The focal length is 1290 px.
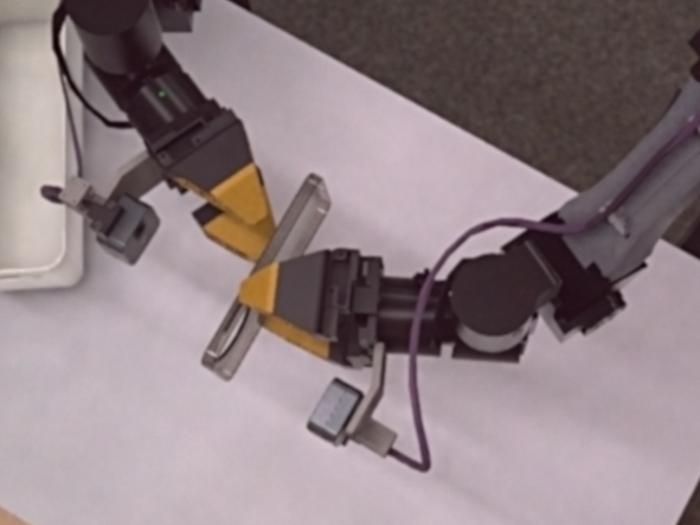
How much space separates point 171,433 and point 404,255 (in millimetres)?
258

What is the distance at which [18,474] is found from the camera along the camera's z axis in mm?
1120

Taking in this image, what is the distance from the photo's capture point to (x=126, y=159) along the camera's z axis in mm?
1195

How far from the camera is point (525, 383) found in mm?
1127

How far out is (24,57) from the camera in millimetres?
1222

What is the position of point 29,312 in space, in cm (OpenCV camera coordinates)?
(-28.3, 4.4, 115.9)

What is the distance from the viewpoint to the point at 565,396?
1.12 meters

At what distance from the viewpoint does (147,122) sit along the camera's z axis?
953 millimetres

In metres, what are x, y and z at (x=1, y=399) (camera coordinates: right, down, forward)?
(-0.301, 0.119, 1.138)

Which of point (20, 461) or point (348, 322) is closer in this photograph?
point (348, 322)

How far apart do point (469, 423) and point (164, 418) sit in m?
0.27

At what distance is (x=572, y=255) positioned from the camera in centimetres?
89.8

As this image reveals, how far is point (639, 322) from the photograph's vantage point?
113.9cm

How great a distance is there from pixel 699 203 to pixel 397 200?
0.80 metres

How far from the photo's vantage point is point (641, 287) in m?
1.15

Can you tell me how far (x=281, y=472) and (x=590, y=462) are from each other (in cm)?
26.8

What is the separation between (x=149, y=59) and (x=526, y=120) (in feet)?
3.33

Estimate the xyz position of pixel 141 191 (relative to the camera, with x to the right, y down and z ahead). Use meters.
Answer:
(-0.156, -0.053, 0.981)

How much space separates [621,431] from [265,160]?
403mm

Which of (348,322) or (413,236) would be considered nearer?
(348,322)
